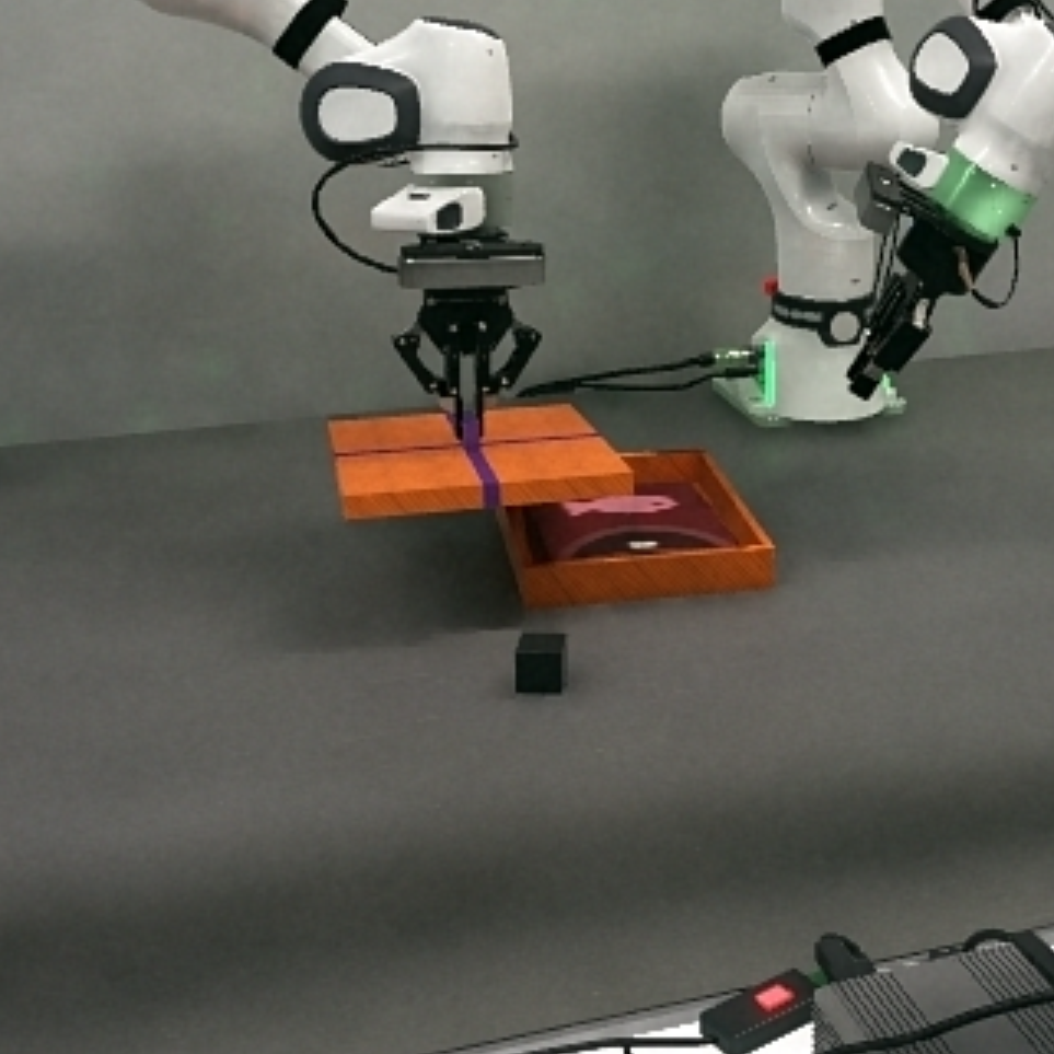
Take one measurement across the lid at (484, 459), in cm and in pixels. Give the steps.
Actual size ≈ 23.9 cm
Edges: (335, 470), (613, 450)
Size in pixels = √((613 − 335)² + (470 − 450)²) = 279 px
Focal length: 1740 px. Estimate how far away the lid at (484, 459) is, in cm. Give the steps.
Distance from the camera = focal length × actual size / size in pixels = 1740 × 23.9 / 279 = 149.1 cm
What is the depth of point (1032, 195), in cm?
150.3
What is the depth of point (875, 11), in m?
1.915
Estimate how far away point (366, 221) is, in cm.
205.2
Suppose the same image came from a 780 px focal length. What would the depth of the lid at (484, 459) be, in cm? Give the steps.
Distance from the camera = focal length × actual size / size in pixels = 780 × 23.9 / 279 = 66.8 cm
